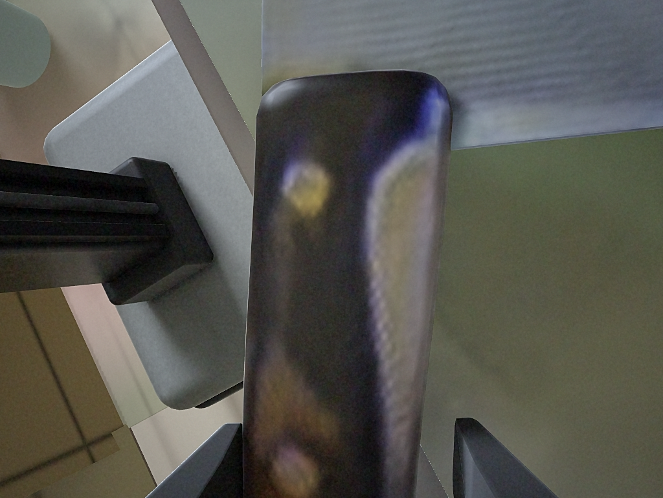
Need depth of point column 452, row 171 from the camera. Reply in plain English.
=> The distance from the camera to point column 452, row 171 is 25.0cm.
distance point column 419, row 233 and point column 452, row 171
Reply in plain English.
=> The distance separating point column 419, row 233 and point column 452, row 171 is roughly 15.6cm.
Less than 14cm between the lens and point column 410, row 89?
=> yes
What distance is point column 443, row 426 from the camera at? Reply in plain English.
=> The estimated depth of point column 443, row 426 from the camera is 25.3cm.
